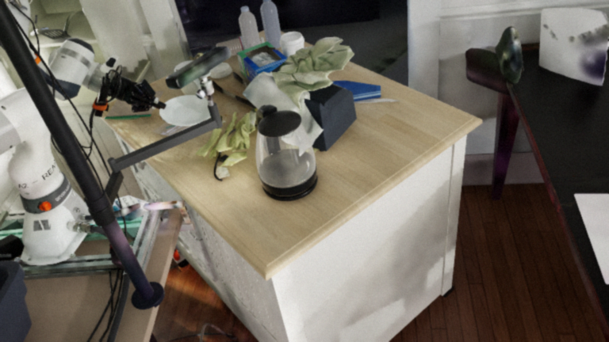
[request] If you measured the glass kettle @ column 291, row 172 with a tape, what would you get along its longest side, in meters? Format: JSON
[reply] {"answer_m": 0.22}
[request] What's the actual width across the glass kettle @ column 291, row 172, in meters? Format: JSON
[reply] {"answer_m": 0.15}
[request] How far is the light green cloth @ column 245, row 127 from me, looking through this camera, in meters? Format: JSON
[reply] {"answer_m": 1.49}
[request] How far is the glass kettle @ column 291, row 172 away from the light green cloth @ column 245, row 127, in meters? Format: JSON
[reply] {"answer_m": 0.29}
